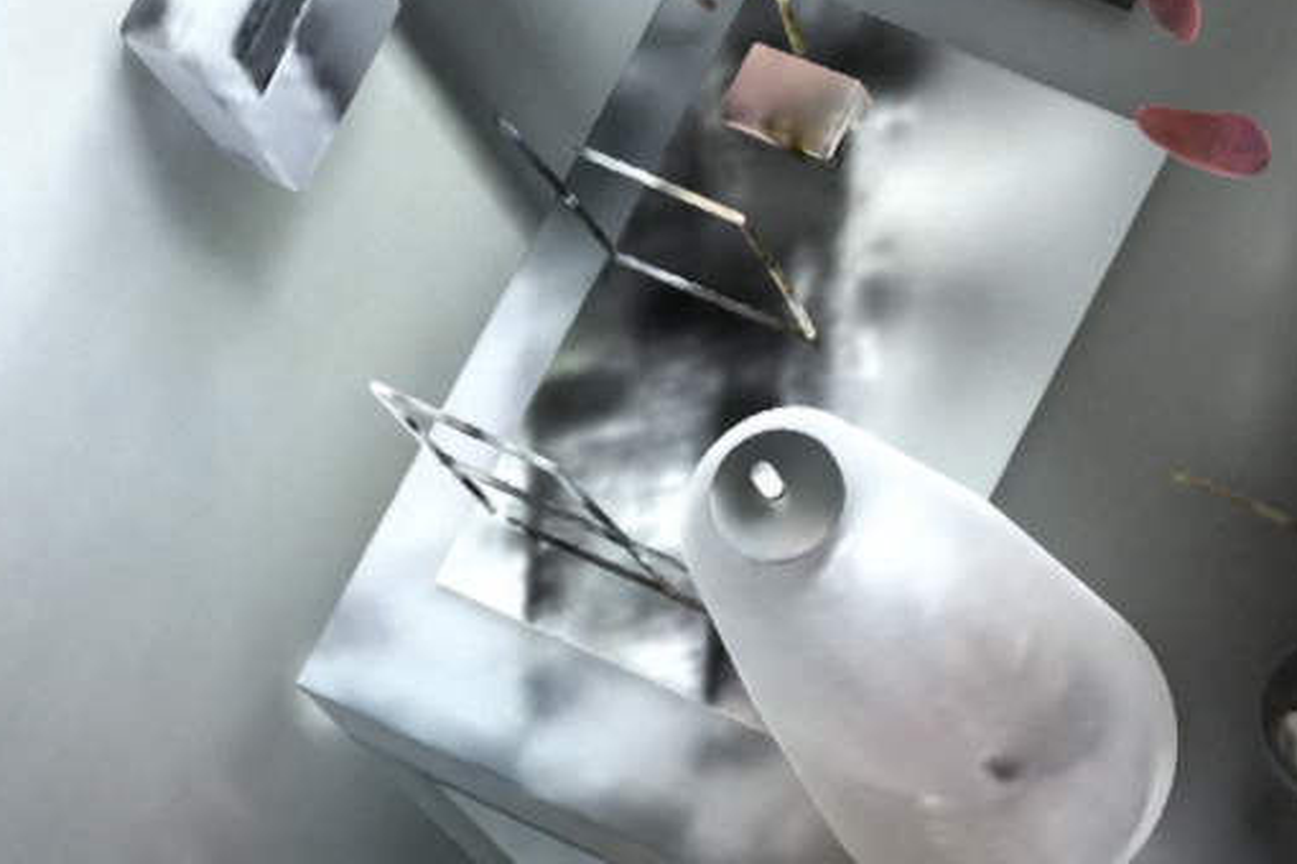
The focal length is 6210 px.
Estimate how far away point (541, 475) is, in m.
1.826
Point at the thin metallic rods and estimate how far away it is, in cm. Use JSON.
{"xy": [577, 490], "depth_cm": 172.0}
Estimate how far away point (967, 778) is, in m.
1.669
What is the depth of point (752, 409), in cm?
181.6
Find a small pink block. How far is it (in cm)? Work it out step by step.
Pixel: (806, 113)
Opposite edges: (734, 80), (858, 132)
Size in pixels = sqrt((858 - 734)^2 + (132 - 80)^2) = 134 px
Real size: about 4.0 cm
Depth = focal length * real size / size in pixels = 6210 * 4.0 / 134 = 185.4 cm
